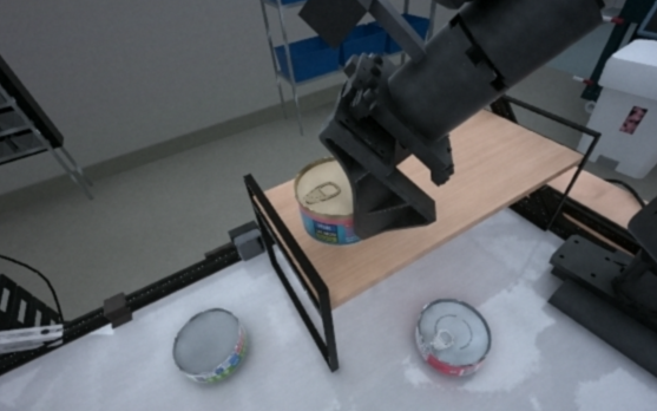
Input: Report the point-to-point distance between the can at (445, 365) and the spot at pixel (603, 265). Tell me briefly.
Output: Roughly 26.2 centimeters in a straight line.
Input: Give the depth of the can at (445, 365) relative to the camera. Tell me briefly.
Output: About 36.4 centimeters.
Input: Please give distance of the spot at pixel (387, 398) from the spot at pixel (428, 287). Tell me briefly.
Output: Roughly 16.3 centimeters.
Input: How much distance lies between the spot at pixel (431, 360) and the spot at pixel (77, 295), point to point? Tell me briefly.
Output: ~175.8 centimeters
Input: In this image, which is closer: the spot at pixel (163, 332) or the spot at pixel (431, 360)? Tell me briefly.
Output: That would be the spot at pixel (431, 360).
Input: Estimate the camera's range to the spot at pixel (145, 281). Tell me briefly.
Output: Depth: 155.7 centimeters.
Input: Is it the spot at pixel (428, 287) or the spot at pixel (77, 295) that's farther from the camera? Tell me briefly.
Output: That's the spot at pixel (77, 295).
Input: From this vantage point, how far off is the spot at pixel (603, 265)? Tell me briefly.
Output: 42.1 centimeters from the camera.
